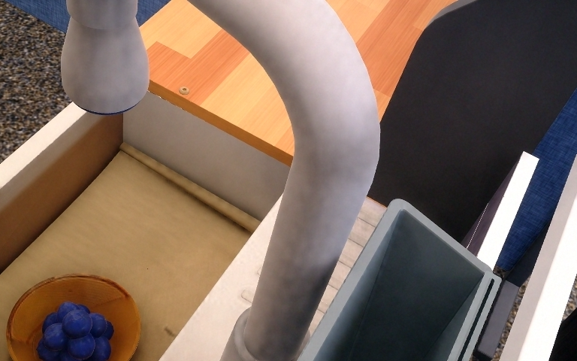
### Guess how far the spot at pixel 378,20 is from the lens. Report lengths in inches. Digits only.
23.5

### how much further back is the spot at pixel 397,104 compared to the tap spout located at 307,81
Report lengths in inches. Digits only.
8.6

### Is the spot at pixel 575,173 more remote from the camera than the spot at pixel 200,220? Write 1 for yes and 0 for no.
0

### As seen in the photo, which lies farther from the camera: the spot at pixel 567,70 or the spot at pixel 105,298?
spot at pixel 105,298

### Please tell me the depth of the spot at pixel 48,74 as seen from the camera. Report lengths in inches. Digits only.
47.8

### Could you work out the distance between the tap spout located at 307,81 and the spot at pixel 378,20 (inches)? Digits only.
16.5

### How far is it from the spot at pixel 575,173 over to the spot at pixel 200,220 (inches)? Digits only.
15.3

